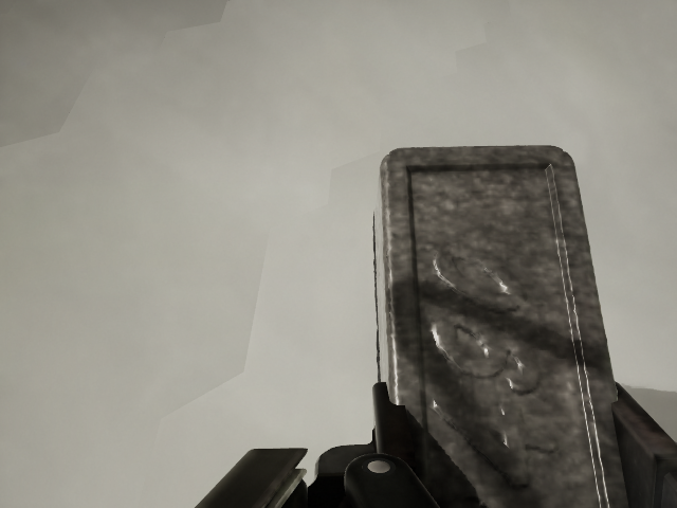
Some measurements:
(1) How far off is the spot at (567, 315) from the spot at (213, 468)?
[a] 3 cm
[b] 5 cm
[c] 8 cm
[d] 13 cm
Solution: [d]
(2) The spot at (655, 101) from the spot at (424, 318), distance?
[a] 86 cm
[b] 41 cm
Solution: [b]
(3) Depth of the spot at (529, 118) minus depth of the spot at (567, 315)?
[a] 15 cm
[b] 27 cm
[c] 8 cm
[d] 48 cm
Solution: [b]
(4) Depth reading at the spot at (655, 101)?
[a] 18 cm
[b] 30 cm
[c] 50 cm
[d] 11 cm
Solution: [c]
